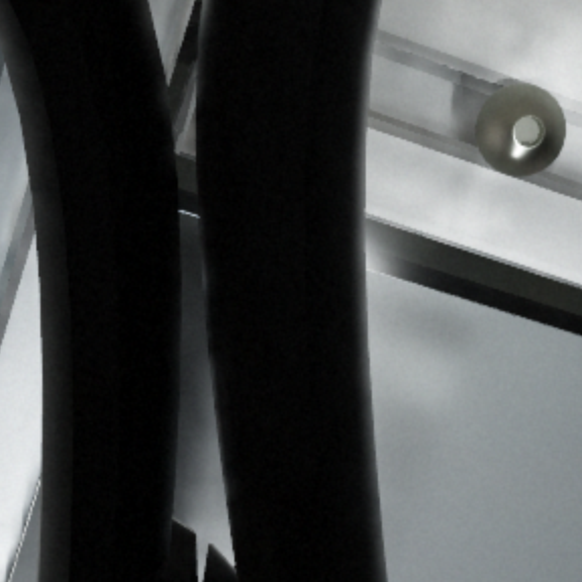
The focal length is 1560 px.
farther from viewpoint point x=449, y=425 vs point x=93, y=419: Point x=449, y=425.
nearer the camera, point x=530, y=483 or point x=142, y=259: Point x=142, y=259.
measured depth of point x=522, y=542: 18.6 centimeters.
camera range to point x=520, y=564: 18.6 centimeters.
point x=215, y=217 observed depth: 6.5 centimeters.
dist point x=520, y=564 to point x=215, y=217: 13.1 centimeters.
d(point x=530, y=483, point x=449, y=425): 1.3 centimeters.
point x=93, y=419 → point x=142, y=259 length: 0.7 centimeters.
